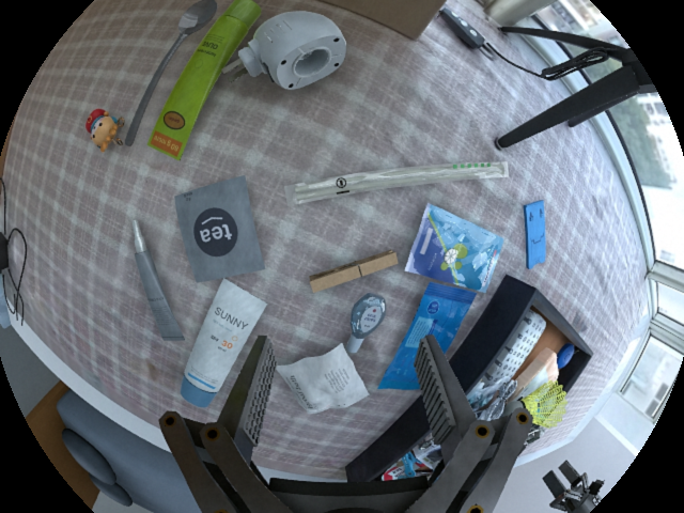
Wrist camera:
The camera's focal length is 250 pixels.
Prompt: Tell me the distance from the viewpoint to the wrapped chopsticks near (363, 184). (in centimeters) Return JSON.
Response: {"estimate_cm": 18.2}

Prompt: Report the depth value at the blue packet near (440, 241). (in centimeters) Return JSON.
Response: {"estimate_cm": 19.9}

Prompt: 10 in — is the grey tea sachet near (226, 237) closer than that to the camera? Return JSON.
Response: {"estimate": true}

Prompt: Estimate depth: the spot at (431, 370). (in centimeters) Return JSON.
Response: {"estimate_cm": 10.1}

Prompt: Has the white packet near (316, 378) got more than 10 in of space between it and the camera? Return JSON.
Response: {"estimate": false}

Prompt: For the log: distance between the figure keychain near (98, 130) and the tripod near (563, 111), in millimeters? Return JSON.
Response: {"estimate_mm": 404}

